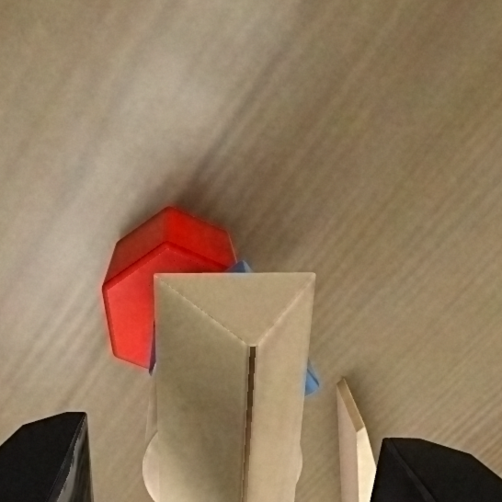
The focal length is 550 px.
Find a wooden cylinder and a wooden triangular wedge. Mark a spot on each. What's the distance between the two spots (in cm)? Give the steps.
Wooden cylinder: at (153, 462), depth: about 10.1 cm
Wooden triangular wedge: at (237, 493), depth: about 7.5 cm
Gap across the image: about 1.4 cm
Depth gap = 10.1 - 7.5 = 2.6 cm
Distance = sqrt(gap across the image^2 + depth gap^2) = sqrt(1.4^2 + 2.6^2) = 3.0 cm
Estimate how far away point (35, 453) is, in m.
0.082
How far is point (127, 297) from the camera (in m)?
0.152
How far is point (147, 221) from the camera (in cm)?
18.2
